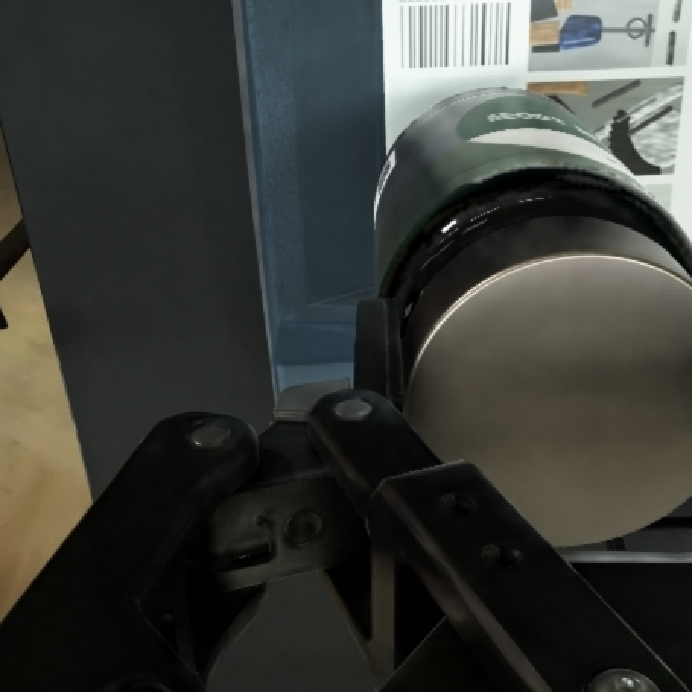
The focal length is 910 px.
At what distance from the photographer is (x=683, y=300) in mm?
138

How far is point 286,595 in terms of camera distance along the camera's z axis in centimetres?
45.7

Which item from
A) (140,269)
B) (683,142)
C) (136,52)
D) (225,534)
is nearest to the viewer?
(225,534)

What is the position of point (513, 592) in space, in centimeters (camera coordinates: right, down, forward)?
(1.5, 2.2, 8.2)

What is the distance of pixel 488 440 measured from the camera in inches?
5.87

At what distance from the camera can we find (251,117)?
266 millimetres

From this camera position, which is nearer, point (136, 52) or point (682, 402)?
point (682, 402)

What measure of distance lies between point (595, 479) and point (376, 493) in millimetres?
65

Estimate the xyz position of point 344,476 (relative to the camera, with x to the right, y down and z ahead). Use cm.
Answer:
(0.0, 1.6, 10.9)

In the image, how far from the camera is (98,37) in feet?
1.122

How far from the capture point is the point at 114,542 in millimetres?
96

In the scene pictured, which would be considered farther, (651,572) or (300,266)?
(300,266)

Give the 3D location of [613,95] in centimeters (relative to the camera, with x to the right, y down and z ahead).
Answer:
(7.6, -7.1, 25.9)

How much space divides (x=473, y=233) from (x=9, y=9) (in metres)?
0.254

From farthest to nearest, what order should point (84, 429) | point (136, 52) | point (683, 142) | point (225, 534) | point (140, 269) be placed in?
1. point (84, 429)
2. point (140, 269)
3. point (136, 52)
4. point (683, 142)
5. point (225, 534)

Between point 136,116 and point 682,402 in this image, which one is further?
point 136,116

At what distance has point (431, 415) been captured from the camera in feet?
0.485

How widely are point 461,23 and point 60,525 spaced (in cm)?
124.0

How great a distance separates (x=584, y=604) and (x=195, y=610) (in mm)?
57

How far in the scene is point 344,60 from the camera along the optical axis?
10.06 inches

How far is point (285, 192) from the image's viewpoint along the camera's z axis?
270mm

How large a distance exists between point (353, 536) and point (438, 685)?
42 millimetres

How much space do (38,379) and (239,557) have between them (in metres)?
1.197
